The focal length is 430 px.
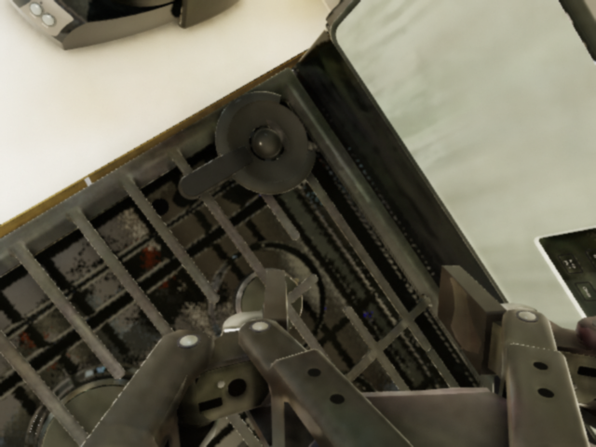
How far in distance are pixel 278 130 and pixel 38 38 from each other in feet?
0.798

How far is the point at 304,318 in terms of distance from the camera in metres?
0.494

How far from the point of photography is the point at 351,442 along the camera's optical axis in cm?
7.1

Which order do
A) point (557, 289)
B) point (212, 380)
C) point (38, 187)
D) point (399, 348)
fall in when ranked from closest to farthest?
1. point (212, 380)
2. point (557, 289)
3. point (38, 187)
4. point (399, 348)

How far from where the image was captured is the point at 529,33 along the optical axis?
275mm

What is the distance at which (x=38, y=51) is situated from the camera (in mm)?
408

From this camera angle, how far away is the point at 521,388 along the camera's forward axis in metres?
0.084

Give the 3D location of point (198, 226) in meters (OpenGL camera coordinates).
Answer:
(-0.104, -0.003, -0.453)

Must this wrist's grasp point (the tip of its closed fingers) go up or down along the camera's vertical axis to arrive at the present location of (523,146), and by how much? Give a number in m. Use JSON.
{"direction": "up", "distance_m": 0.083}

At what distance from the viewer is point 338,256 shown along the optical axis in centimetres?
52.3

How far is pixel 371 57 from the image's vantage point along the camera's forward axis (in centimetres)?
36.9

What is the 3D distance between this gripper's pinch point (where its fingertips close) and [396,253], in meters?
0.324

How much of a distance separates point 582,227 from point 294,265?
0.926 feet

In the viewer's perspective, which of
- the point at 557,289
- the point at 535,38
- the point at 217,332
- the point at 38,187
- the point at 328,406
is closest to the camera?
the point at 328,406

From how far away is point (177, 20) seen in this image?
0.457m

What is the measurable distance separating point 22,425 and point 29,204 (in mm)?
203

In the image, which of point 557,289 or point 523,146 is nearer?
point 523,146

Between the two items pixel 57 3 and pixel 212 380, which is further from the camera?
pixel 57 3

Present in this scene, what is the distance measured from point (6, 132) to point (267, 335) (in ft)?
1.302

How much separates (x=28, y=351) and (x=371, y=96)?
0.388m

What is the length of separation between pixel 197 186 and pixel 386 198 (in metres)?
0.225

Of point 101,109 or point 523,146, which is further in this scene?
point 101,109

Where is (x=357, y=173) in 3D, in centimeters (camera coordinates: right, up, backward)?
(6.5, 5.5, -47.2)

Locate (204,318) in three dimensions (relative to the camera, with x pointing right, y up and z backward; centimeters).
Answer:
(-10.0, -10.2, -46.1)

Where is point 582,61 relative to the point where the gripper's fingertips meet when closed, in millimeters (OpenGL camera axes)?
(150, 125, -95)

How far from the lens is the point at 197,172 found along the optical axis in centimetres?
40.7

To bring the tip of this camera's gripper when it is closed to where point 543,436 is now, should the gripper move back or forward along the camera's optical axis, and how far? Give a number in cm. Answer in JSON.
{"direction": "back", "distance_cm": 9.6}
